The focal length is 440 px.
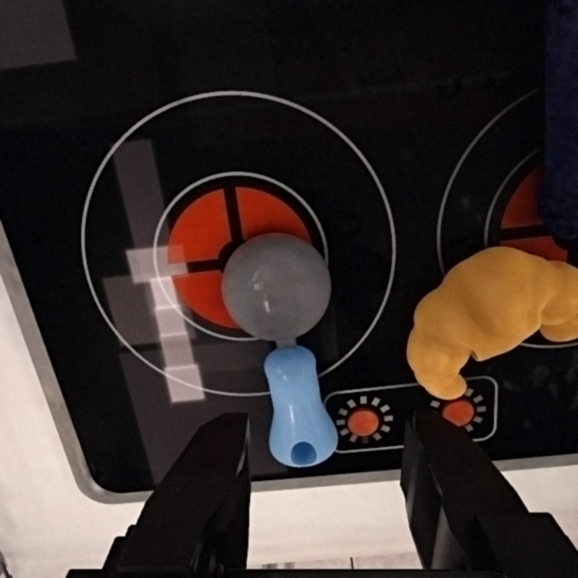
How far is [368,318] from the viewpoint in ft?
0.52

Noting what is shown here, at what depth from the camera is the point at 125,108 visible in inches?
5.27

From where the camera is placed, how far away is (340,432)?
0.570ft

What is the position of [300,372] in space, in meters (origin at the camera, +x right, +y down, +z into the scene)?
(0.004, 0.028, 0.146)

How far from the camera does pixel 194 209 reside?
0.14m

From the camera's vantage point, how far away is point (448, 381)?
149 millimetres

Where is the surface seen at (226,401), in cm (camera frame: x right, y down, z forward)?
(-2.4, 4.3, 16.9)

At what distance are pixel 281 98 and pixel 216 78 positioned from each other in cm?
2.0

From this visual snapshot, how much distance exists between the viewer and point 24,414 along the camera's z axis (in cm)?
17.6

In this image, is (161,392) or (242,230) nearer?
(242,230)

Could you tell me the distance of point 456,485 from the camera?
87 mm

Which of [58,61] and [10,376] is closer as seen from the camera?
[58,61]

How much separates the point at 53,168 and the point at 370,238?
4.10 inches

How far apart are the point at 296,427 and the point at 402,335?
5.0 centimetres

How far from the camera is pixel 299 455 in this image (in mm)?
159

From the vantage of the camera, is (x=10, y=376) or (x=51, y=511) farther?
(x=51, y=511)

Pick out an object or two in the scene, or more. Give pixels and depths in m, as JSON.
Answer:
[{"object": "orange yellow croissant", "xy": [542, 296], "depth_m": 0.133}]
